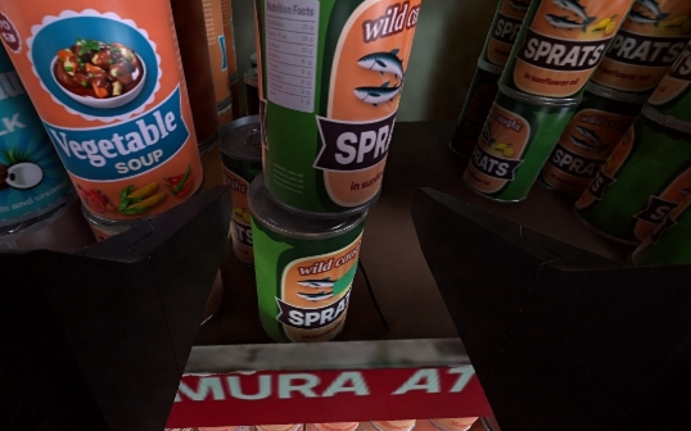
(1) Ranking the green fish can at (323,164) and the spot at pixel (590,75) by distance from the camera, which comes out farther? Reply in plain English.
Solution: It would be the spot at pixel (590,75).
(2) Tell which is farther away: the orange can at (86,23) or the spot at pixel (314,379). Reply in plain English.
Solution: The spot at pixel (314,379), it's more distant.
(3) Estimate depth: the spot at pixel (522,341). Reply in plain English.
Solution: 7.2 cm, roughly.
(4) What is the distance between the camera and the spot at pixel (432,86)? Reply in plain English.
Solution: Somewhere near 39.4 cm.
